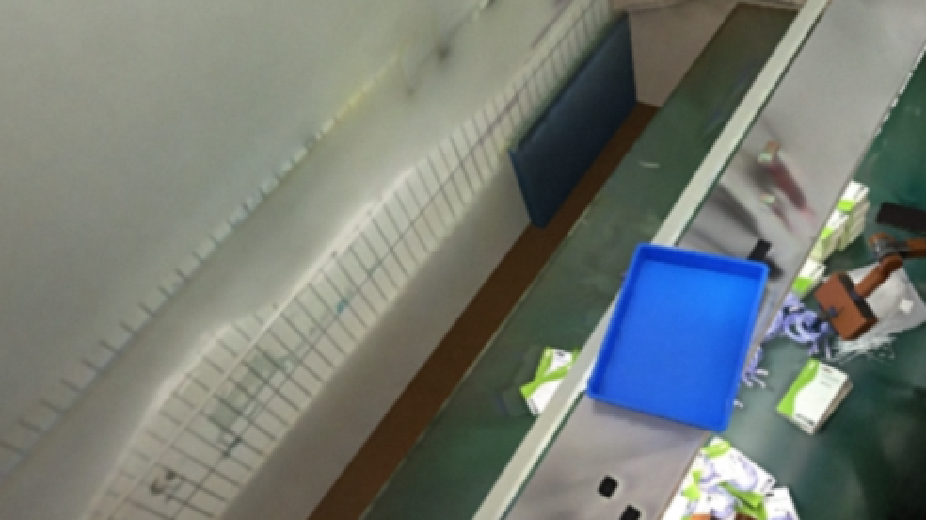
**Question:** Grasp planning: width of the blue tray at pixel (686, 328)? A rough figure will do. Tell me briefly.
**Answer:** Around 0.3 m across.

